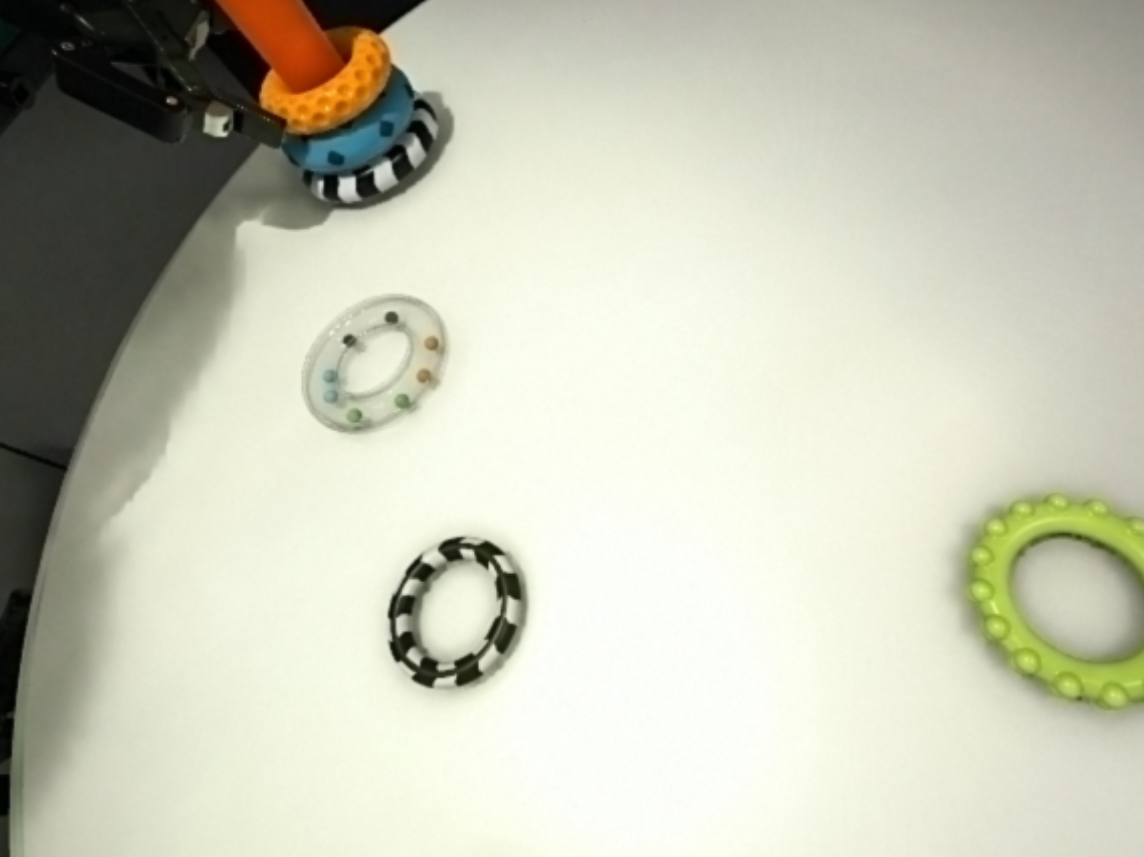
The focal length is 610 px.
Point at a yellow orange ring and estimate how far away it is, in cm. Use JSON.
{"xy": [358, 93], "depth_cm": 37.1}
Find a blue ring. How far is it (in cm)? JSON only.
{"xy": [397, 109], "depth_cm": 39.4}
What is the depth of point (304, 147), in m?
0.389
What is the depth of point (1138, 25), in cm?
32.7
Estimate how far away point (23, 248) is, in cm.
121.4
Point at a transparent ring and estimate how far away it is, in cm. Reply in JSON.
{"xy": [387, 316], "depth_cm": 33.5}
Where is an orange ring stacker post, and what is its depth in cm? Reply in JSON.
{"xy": [296, 39], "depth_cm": 35.8}
